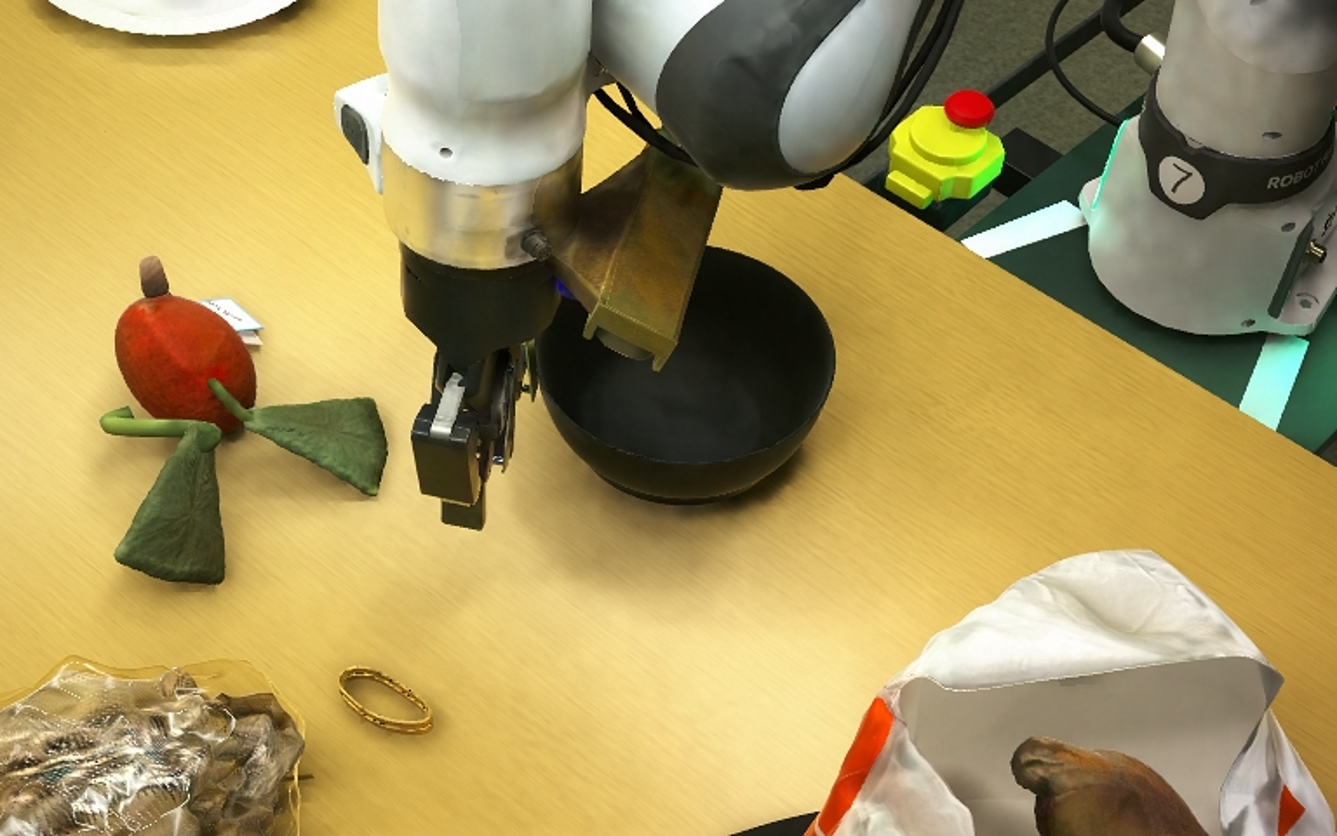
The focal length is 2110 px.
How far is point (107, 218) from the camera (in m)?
1.317
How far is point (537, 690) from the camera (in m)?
1.101
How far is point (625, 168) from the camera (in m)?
0.969
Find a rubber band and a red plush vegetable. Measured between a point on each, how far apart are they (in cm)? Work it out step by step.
Rubber band: pixel (408, 725), depth: about 107.0 cm
Red plush vegetable: pixel (188, 384), depth: about 115.0 cm
Offset in the image plane: about 21.7 cm
Depth offset = 115.0 - 107.0 = 8.0 cm
Straight-line distance = sqrt(offset in the image plane^2 + depth offset^2) = sqrt(21.7^2 + 8.0^2) = 23.1 cm
